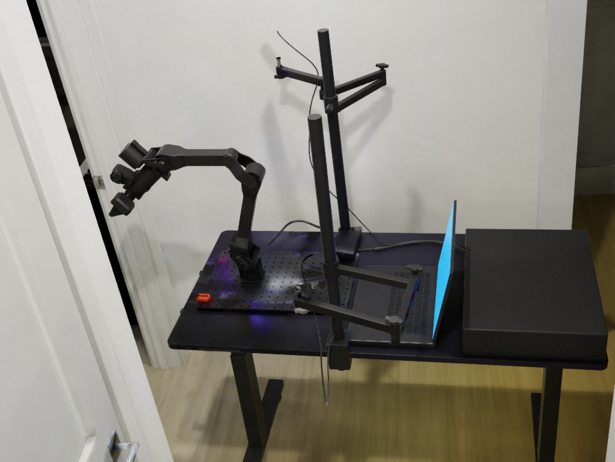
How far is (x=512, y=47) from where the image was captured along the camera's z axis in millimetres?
2541

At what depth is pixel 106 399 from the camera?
1.72 meters

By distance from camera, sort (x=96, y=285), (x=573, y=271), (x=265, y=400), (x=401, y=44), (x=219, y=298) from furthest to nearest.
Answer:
(x=265, y=400), (x=401, y=44), (x=219, y=298), (x=573, y=271), (x=96, y=285)

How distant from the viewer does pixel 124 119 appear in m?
2.81

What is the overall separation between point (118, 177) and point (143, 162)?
0.10 meters

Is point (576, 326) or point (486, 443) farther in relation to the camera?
point (486, 443)

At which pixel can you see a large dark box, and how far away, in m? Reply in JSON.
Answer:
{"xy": [537, 291], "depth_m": 2.104}

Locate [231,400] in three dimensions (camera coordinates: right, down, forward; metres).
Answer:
(-0.306, 0.684, 3.142)

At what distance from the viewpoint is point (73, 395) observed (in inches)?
62.19

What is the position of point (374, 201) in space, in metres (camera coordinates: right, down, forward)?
(0.252, -0.109, 2.932)

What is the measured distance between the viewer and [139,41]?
2683mm

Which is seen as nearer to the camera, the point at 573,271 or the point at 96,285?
the point at 96,285

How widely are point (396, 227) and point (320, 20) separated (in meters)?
0.85

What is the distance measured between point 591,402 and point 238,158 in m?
1.66

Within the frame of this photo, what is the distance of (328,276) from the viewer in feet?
6.54

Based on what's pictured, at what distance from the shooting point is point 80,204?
164.6cm

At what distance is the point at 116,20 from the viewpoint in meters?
2.65

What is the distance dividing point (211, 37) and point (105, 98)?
421 millimetres
